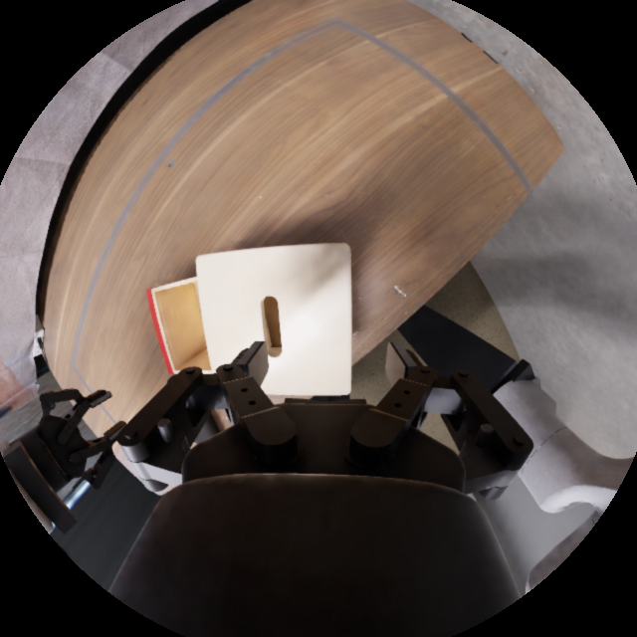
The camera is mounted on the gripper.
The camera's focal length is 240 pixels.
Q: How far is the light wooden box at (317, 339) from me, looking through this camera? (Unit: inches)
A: It's 8.7 in away.
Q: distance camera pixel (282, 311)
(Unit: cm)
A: The camera is 21.6 cm from pixel (282, 311).
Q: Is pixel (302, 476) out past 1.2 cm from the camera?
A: Yes.
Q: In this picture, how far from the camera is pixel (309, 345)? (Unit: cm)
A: The camera is 22.2 cm from pixel (309, 345).
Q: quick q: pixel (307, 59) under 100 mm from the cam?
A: No.
